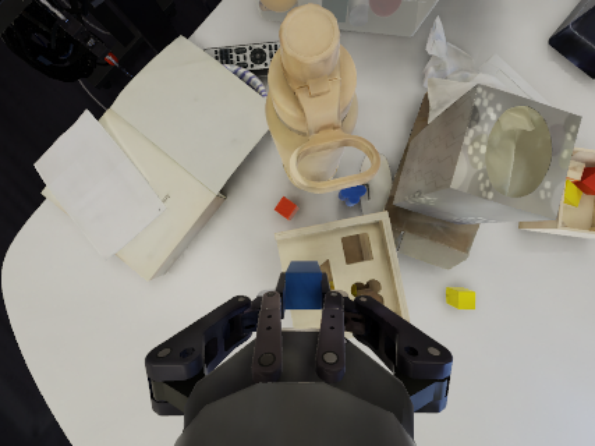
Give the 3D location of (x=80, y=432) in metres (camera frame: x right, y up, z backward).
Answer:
(-0.397, -0.389, -0.413)

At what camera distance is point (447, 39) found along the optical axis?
379 mm

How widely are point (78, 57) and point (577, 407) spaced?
1.179 m

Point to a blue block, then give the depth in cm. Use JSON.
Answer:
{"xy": [297, 278], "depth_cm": 16.7}

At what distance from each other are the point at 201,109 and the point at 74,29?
17.8cm

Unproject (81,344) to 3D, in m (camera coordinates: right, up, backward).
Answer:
(-0.398, -0.228, -0.417)

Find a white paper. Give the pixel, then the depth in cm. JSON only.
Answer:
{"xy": [105, 197], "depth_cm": 37.3}

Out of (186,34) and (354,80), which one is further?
(186,34)

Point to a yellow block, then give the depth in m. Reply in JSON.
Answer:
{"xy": [453, 298], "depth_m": 0.349}

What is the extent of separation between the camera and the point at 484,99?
0.197 m

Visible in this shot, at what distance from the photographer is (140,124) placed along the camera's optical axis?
0.374 metres

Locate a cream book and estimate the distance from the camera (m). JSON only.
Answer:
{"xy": [166, 114], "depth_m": 0.368}

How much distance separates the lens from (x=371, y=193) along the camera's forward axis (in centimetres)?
38.0

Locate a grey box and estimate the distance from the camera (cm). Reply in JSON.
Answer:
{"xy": [524, 177], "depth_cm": 19.4}

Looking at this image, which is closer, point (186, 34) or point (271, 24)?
point (271, 24)

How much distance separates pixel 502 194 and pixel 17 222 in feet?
6.686

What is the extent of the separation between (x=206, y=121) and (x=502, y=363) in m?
0.675

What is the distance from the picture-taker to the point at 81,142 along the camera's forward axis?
14.96 inches

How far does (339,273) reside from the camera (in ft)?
0.842

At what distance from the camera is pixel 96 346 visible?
41.4cm

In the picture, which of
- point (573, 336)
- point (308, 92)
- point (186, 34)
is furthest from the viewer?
point (186, 34)

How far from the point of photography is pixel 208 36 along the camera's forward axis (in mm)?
412
